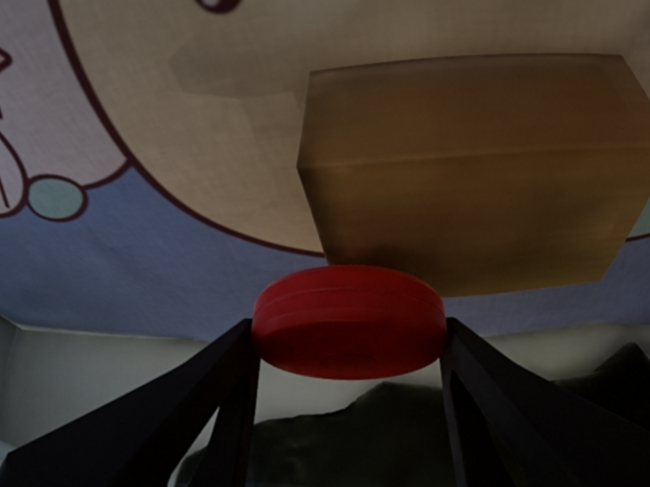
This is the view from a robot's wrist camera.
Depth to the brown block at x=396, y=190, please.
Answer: 8.9 cm.
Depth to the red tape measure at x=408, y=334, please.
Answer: 9.2 cm.
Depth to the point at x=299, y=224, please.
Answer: 16.1 cm.
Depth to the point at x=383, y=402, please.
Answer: 21.3 cm.
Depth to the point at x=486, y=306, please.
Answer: 20.3 cm.
